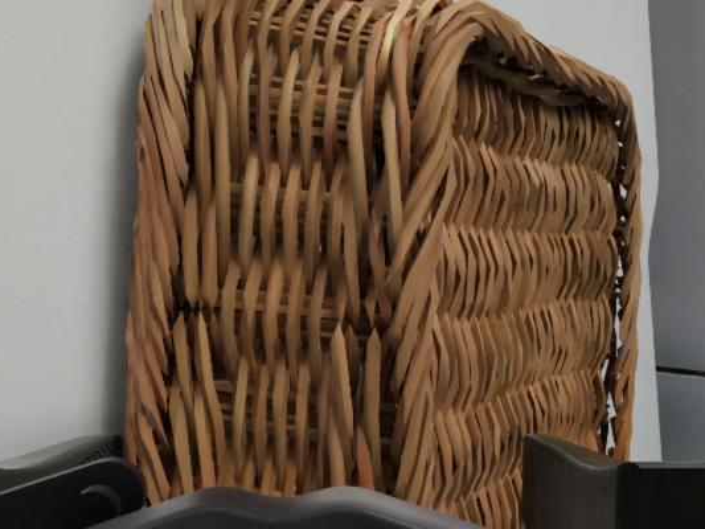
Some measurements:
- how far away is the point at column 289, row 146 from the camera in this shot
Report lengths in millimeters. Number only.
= 178
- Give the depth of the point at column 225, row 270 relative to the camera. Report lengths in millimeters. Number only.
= 185
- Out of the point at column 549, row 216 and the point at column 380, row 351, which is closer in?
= point at column 380, row 351
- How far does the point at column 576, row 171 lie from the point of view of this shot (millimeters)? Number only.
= 252
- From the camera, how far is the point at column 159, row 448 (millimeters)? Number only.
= 185
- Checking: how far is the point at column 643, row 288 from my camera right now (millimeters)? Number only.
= 487
